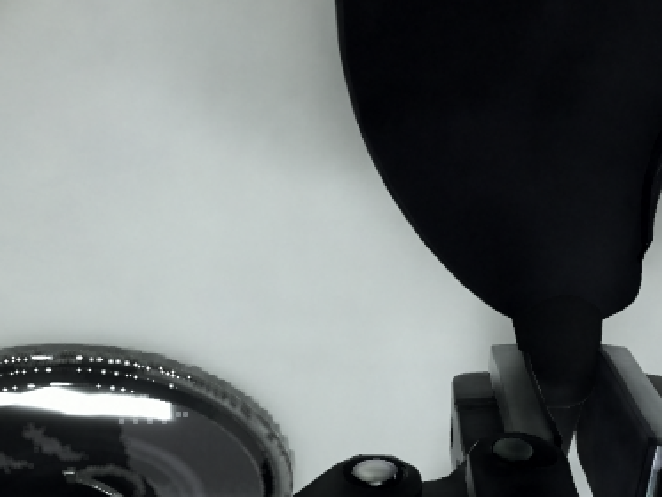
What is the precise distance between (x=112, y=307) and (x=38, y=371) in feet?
0.074

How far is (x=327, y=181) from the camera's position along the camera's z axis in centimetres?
17.8

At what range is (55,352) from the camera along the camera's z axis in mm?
200

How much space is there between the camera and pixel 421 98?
138mm

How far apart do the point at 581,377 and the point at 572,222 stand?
2.5cm

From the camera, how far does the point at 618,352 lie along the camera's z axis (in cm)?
15.7

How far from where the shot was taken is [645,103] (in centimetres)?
14.4

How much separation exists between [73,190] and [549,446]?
0.097 meters

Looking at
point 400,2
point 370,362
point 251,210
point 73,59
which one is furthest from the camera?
point 370,362

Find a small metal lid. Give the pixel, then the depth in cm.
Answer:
(153, 473), 22.2 cm

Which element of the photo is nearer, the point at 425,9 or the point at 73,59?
the point at 425,9

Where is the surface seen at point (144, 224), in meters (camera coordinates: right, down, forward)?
(-0.034, -0.004, 0.182)

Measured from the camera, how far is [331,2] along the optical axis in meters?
0.154

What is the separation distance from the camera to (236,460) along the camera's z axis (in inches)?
8.82

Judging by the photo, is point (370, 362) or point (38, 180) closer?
point (38, 180)

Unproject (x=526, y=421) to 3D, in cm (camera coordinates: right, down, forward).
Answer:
(2.7, 2.4, 13.5)

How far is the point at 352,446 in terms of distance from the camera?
0.760ft
